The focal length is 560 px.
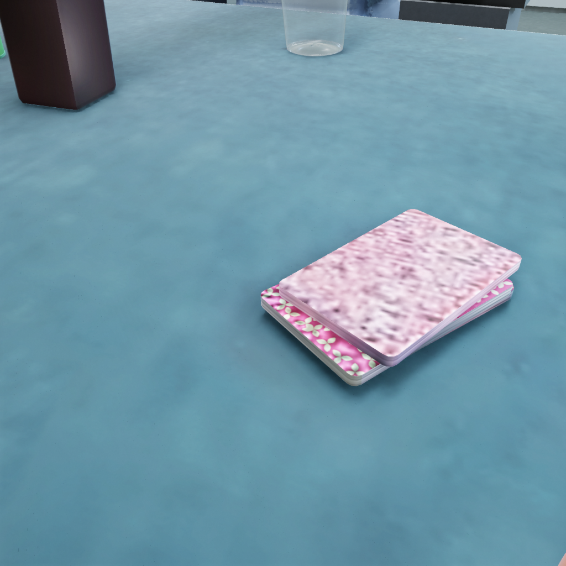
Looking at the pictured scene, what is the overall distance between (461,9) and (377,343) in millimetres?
676

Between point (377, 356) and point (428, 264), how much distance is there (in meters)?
0.057

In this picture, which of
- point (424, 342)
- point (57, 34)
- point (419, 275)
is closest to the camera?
point (424, 342)

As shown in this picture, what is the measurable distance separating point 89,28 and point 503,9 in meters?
0.530

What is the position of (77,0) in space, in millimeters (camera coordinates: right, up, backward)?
(-143, 196, -389)

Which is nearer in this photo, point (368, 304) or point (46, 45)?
point (368, 304)

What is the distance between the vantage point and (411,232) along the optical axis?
0.808 feet

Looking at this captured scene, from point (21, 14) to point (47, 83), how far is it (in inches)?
1.81

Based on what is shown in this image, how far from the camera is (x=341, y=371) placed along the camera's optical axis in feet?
0.619

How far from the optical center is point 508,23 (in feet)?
2.368

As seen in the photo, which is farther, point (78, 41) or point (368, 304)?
point (78, 41)

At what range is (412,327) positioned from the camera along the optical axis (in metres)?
0.196

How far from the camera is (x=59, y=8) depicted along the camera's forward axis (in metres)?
0.376

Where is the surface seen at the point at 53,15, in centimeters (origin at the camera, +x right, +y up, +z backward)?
(-15.4, 18.0, -37.7)

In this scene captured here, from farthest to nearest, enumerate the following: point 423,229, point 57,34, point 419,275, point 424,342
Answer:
point 57,34 > point 423,229 > point 419,275 > point 424,342

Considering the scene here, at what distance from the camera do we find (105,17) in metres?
0.421

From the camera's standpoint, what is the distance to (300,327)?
0.204m

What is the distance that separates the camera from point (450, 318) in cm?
20.3

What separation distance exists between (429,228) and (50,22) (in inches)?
11.85

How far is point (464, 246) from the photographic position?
237mm

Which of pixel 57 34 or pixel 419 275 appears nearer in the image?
pixel 419 275

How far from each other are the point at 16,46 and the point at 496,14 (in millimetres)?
575

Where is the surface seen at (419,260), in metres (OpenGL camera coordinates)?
(0.056, 0.009, -0.229)
